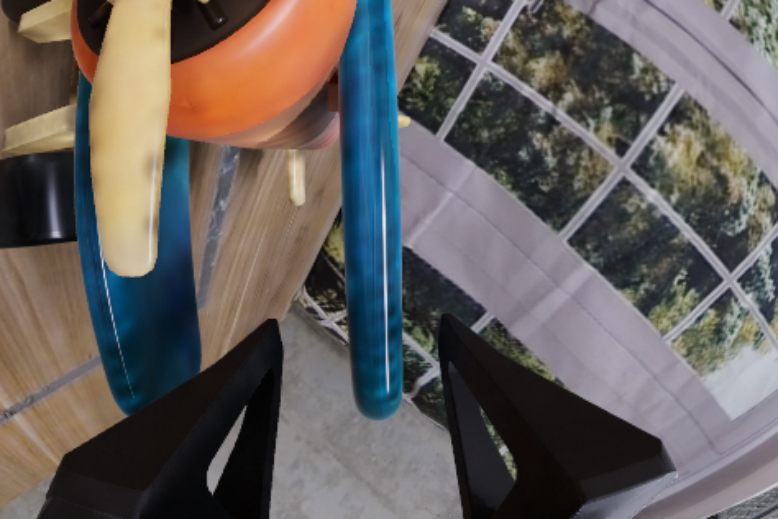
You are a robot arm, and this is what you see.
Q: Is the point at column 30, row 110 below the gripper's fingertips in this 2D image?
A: no
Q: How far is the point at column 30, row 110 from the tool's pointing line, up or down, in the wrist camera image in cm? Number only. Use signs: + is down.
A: -7.4
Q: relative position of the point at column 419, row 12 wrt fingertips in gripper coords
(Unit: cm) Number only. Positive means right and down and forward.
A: 7.1, -12.4, 37.2
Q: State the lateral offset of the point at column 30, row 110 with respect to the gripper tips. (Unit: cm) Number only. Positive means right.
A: -17.8
